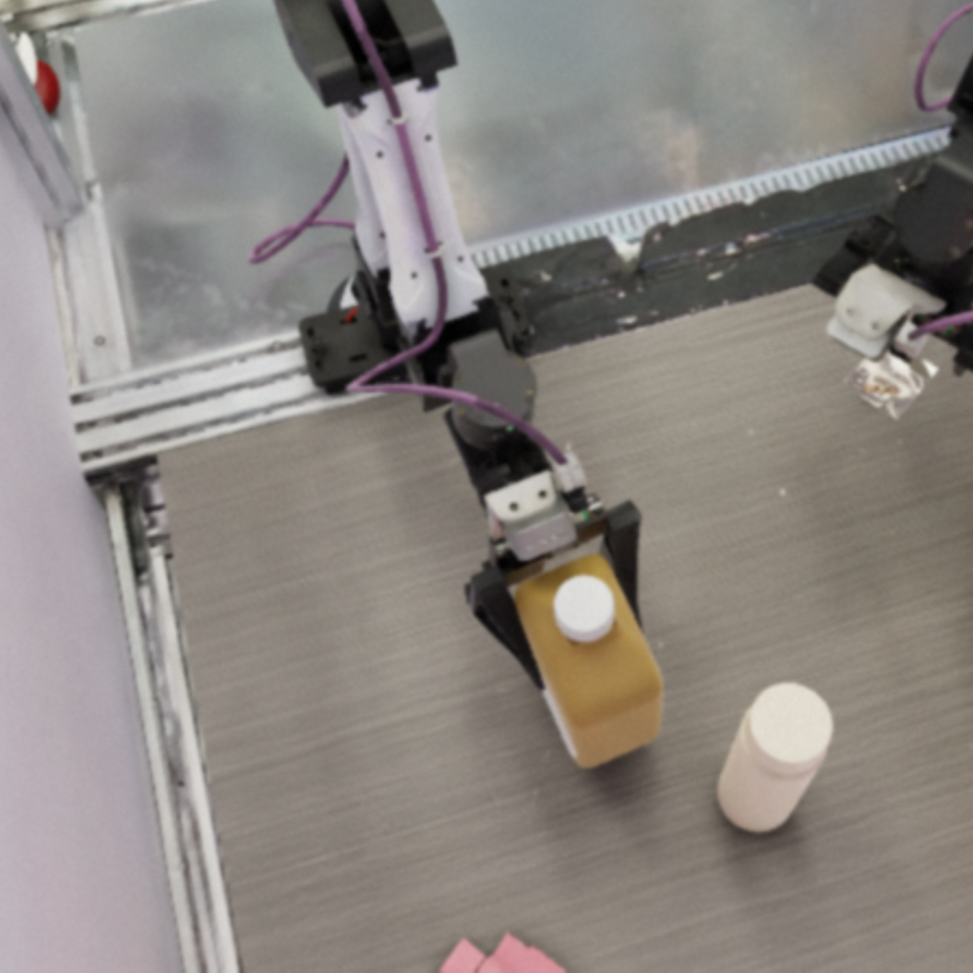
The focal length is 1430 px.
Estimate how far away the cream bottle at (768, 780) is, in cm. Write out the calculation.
Real span ≈ 5.6 cm
Edges: (727, 759), (800, 797)
Span in the image = √((800 − 727)² + (797 − 759)²) = 82 px
Distance from the camera = focal length × real span ÷ span in the image = 1430 × 5.6 ÷ 82 = 97.7 cm
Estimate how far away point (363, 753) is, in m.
1.131
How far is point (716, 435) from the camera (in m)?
1.248
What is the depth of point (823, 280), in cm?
105.1
